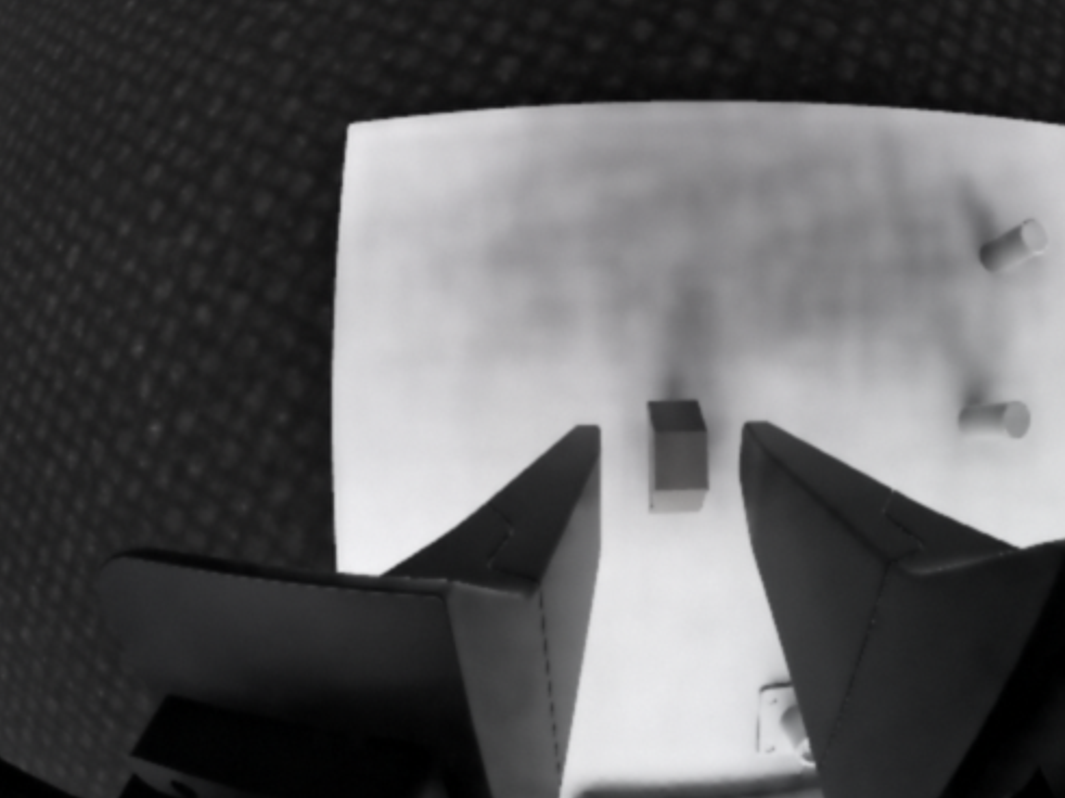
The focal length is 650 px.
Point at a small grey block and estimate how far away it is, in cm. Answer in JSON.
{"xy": [686, 449], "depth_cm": 10.6}
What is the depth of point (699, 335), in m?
0.135
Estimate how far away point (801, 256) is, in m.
0.136
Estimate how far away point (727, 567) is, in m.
0.128
